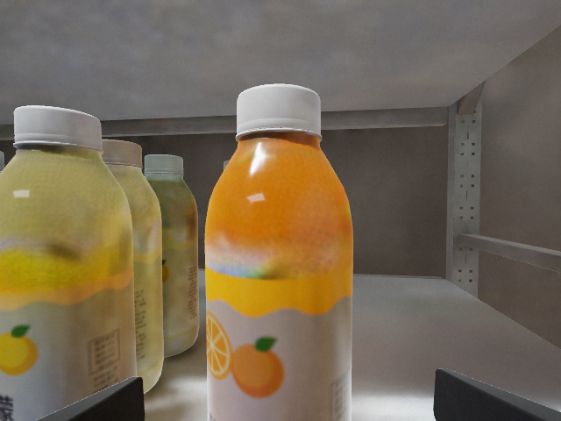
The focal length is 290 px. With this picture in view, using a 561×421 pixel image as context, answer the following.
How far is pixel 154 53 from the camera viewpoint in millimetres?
360

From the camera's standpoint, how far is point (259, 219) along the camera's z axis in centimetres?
10.2

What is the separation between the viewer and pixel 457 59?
375 millimetres

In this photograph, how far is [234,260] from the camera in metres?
0.105

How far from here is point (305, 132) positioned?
0.379 ft

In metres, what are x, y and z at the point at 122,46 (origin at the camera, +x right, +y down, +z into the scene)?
(-0.191, -0.197, 0.346)

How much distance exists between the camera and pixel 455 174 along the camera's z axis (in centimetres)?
54.4

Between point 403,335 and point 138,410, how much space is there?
1.063ft

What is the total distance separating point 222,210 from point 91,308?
9.2cm

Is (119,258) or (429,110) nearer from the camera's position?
(119,258)

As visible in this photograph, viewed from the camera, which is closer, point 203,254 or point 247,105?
point 247,105

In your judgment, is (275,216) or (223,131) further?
(223,131)

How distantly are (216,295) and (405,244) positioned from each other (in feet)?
1.954

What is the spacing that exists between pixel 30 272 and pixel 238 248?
102 millimetres

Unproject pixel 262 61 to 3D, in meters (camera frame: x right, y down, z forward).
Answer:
(-0.024, -0.198, 0.383)

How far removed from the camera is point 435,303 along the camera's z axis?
0.437 meters

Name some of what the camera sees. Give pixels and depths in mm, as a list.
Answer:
- orange juice bottle [274, 233]: 101 mm

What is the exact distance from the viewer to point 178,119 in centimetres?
64.0
